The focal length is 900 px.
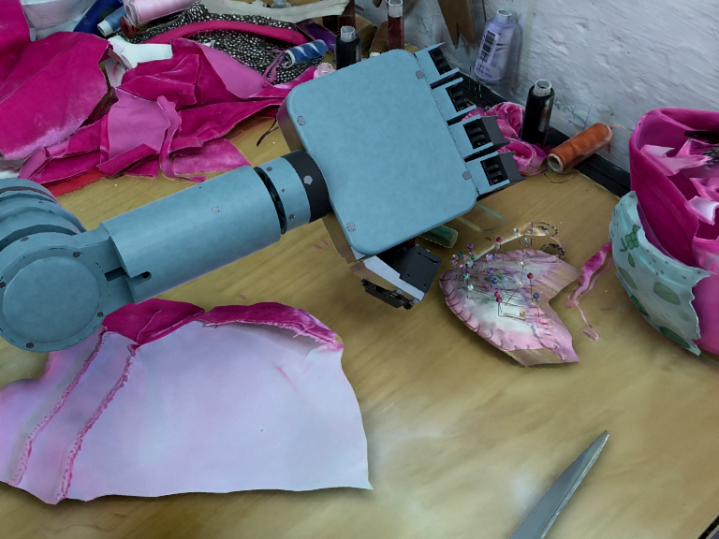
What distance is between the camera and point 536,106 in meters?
0.678

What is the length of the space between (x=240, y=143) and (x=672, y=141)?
1.110 feet

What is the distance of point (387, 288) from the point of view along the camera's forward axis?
20.75 inches

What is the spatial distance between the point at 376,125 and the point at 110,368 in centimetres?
22.3

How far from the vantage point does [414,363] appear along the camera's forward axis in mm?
587

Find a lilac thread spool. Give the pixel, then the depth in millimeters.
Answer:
[496, 50], 750 millimeters

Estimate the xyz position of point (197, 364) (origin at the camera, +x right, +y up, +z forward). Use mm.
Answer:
(-102, -59, 564)

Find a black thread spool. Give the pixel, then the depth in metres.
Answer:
[536, 109], 0.680 metres

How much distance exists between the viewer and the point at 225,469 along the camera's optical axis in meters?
0.530

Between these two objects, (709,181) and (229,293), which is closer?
(709,181)

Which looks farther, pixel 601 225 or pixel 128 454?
pixel 601 225

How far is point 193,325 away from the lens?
58.9 centimetres

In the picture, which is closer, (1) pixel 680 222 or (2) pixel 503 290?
(1) pixel 680 222

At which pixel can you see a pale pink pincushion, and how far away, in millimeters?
(501, 290), 598 millimeters

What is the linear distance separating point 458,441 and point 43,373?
0.868 feet

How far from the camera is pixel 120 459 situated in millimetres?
534

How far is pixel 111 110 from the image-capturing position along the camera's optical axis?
0.721 m

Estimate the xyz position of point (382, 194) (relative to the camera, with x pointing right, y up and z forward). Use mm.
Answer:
(13, 44, 525)

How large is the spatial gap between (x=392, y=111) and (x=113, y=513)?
0.286m

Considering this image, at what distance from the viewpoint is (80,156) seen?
713 mm
